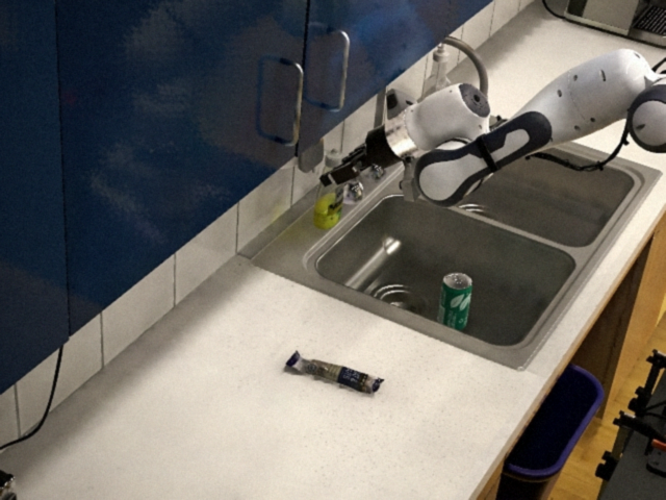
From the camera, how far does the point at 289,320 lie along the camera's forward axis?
219.1cm

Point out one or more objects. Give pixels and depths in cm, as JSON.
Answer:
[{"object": "wrapped snack bar", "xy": [369, 382], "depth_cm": 204.4}, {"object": "faucet spout", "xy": [481, 75], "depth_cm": 246.6}, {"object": "soda can", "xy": [456, 317], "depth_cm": 239.3}, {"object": "dish soap bottle", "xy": [328, 217], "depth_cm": 236.4}, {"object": "countertop appliance", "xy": [621, 21], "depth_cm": 329.8}, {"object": "cupboard door", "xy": [154, 104], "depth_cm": 119.8}]

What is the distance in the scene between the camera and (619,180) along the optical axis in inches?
108.27

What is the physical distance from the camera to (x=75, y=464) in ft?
6.10

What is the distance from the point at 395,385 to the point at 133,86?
103.1 cm

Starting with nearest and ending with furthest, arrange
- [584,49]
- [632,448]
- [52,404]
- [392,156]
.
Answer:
1. [52,404]
2. [632,448]
3. [392,156]
4. [584,49]

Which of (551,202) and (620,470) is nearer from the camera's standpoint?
(620,470)

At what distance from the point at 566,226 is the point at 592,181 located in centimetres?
11.9

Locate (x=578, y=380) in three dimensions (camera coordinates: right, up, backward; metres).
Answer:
(0.536, -0.285, -2.725)

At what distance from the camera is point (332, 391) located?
2045mm

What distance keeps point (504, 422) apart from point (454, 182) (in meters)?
0.40

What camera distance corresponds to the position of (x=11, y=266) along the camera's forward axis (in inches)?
42.53

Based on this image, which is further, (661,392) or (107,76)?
(661,392)

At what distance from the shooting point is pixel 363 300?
88.61 inches

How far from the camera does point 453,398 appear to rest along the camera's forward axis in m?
2.06

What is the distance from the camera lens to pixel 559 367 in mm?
2177

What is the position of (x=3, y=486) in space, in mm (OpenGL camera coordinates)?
(-349, -251, -1321)

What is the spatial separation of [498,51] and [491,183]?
47.4cm
